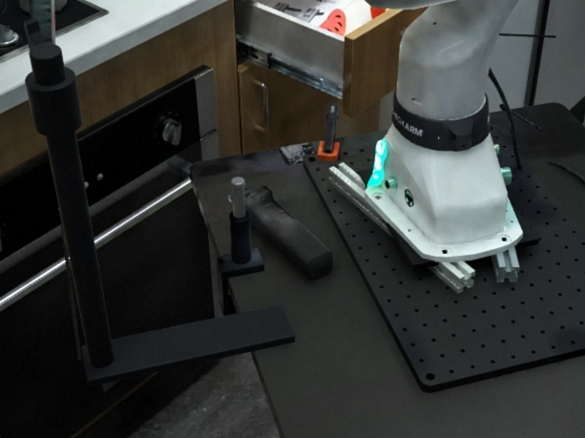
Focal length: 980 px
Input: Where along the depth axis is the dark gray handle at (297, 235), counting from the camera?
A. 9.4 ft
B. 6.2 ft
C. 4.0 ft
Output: C
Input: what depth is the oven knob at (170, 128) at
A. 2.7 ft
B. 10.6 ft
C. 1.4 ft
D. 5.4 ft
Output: D
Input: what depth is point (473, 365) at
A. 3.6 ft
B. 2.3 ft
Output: A
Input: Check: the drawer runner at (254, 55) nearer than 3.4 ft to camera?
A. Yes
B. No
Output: B
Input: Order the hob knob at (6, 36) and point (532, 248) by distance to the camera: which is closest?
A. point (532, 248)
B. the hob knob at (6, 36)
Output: A
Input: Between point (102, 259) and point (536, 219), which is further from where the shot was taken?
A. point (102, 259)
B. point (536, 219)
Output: A
